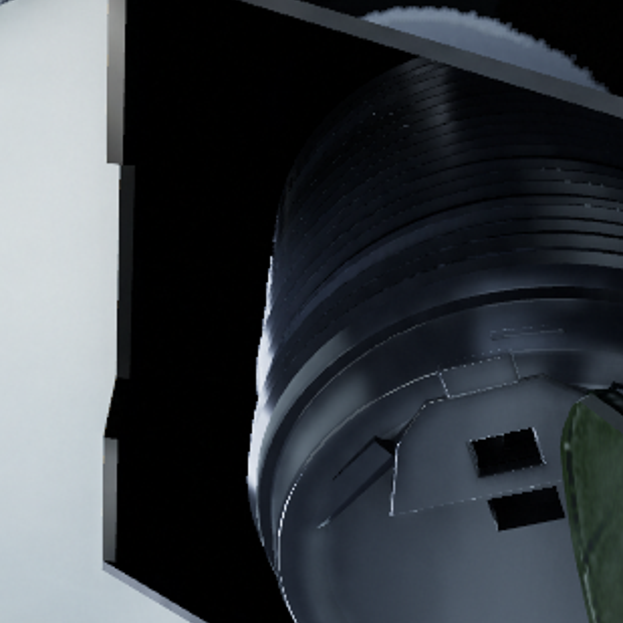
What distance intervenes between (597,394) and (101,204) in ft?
0.470

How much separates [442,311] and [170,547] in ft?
0.367

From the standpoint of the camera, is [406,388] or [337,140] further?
[337,140]

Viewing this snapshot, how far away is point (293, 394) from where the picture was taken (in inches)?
6.98

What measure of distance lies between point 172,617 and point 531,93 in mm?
190

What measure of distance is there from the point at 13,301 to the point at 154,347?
0.035 metres

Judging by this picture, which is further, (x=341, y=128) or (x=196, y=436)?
(x=196, y=436)

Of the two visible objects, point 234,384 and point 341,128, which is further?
point 234,384

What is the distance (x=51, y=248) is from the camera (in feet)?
0.872

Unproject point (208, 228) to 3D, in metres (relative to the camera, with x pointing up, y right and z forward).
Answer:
(0.018, -0.023, 0.257)

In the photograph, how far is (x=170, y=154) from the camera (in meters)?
0.248

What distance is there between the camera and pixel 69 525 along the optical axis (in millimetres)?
314

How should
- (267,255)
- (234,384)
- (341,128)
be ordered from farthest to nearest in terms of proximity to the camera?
(234,384) → (267,255) → (341,128)

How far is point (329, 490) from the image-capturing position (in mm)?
172

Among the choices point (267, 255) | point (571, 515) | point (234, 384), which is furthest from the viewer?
point (234, 384)

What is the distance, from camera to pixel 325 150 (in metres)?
0.231

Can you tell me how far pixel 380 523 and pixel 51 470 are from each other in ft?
0.484

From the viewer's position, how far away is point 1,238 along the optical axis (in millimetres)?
265

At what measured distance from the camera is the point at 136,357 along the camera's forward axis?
24.8cm

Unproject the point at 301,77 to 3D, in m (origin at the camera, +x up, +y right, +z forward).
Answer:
(0.047, -0.002, 0.237)

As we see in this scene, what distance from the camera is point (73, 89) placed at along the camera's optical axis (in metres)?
0.244

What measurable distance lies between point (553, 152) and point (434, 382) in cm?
5.4

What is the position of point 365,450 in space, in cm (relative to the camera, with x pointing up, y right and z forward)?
(-1.9, 0.8, 16.6)
